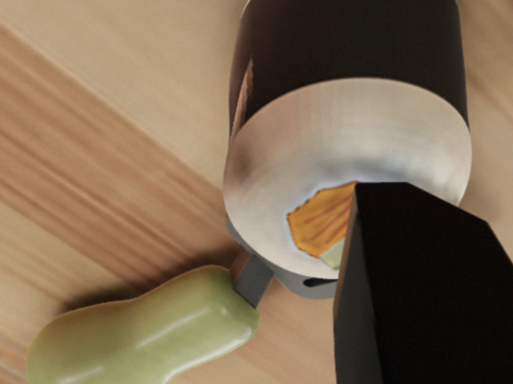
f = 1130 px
Query: In this image, is the spot at (48, 354) less than 0.056 metres from the tips of the fingers? True or false?
Result: false
Query: In this wrist-cam shot, is the spot at (265, 108) on the left or the right side of the fingers? Use a full sentence.
Result: Relative to the gripper, the spot at (265, 108) is on the right.
Query: Along the approach direction, how far is the spot at (265, 108) past the fingertips? Use a full sentence.
Result: Depth-wise, along the approach, the spot at (265, 108) lies in front of the fingers by 0.034 metres.
